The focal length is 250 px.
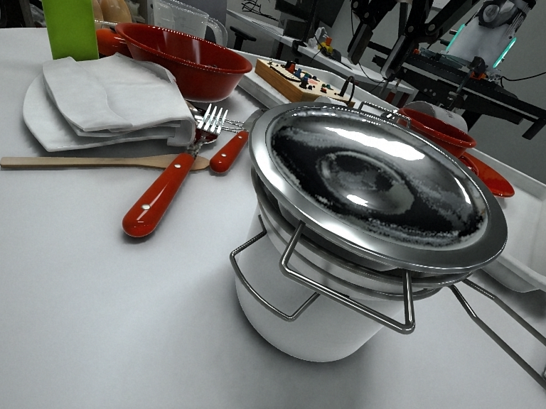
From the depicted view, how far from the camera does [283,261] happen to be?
52 millimetres

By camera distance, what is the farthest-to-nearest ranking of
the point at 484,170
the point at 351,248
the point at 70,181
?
the point at 484,170 > the point at 70,181 > the point at 351,248

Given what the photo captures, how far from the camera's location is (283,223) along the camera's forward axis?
0.254 ft

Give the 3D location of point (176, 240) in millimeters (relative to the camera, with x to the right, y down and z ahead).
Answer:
(-59, 22, 157)

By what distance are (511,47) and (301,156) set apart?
6.862 ft

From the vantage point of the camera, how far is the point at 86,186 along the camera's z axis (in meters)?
0.17

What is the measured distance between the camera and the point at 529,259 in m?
0.25

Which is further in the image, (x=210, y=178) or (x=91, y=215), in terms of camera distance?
(x=210, y=178)

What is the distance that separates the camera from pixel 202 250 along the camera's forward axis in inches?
6.17

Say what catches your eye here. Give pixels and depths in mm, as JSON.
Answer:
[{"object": "red handled fork", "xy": [163, 189], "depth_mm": 170}, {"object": "dish towel", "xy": [113, 106], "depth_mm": 216}, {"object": "red bowl", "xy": [197, 50], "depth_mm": 391}]

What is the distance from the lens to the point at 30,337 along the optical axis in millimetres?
103

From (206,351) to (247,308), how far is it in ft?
0.08

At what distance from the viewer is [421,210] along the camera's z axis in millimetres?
91

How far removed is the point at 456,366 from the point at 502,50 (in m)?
0.91

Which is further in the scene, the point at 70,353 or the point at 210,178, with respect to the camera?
the point at 210,178

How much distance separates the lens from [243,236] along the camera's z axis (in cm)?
17.5

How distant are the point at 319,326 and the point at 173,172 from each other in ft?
0.48

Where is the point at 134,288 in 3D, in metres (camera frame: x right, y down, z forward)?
(-0.069, 0.042, 0.128)
